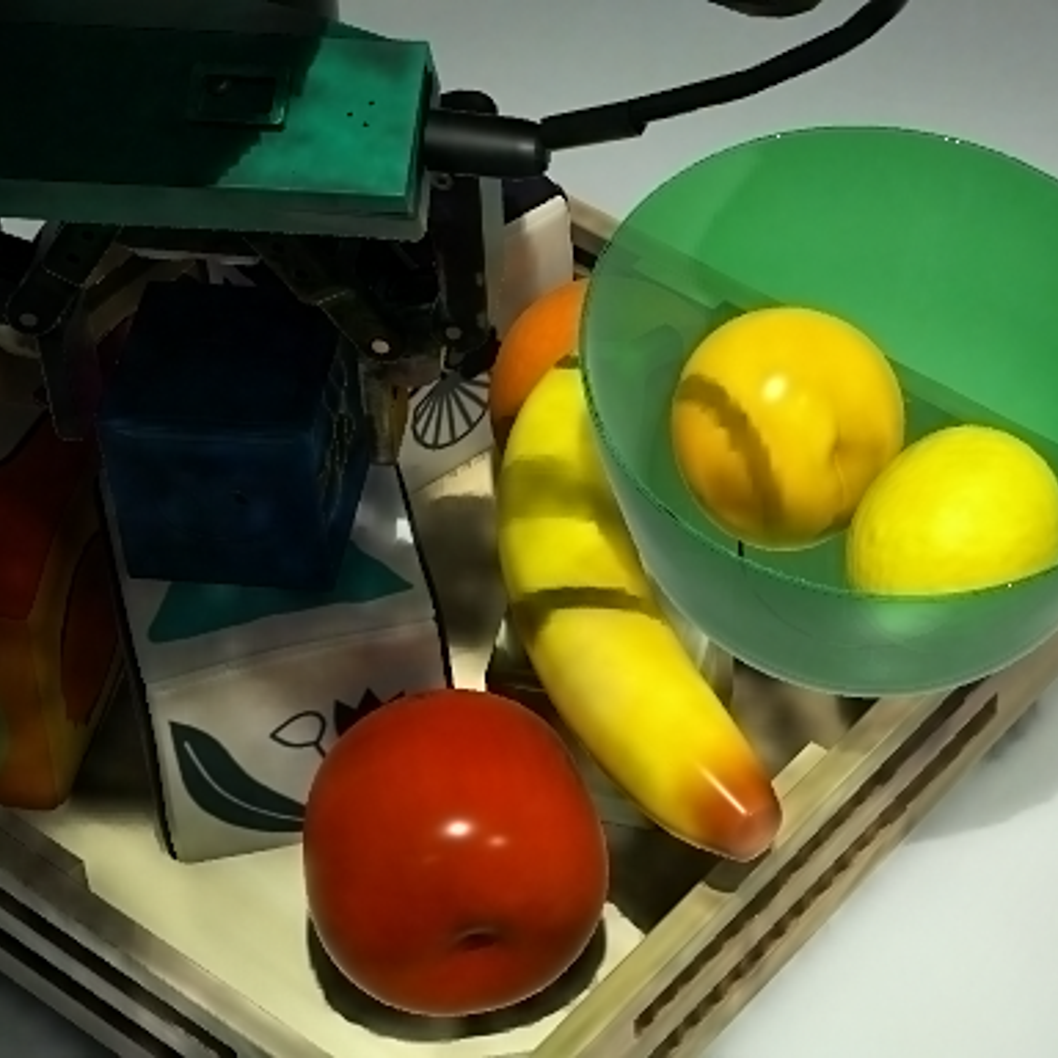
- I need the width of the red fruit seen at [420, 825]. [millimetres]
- 74 millimetres
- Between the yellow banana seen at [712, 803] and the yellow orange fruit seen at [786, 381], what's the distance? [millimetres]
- 114 millimetres
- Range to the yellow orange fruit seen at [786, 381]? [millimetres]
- 859 millimetres
